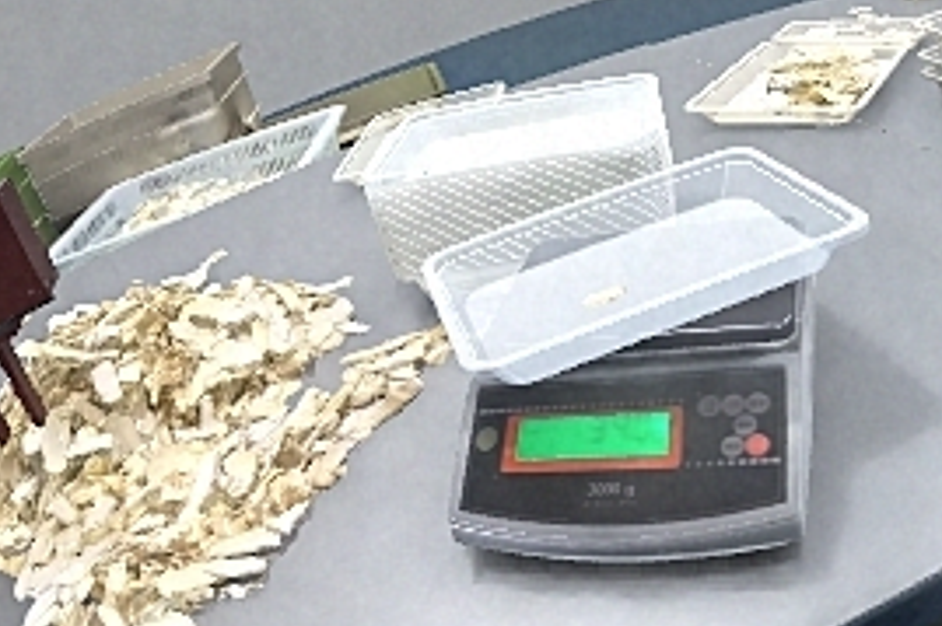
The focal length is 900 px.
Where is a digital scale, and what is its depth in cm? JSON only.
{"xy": [604, 456], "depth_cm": 46.0}
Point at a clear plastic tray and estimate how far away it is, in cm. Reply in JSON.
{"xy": [751, 222], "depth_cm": 55.7}
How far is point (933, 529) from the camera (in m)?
0.430
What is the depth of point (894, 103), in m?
0.913
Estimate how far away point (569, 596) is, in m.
0.457
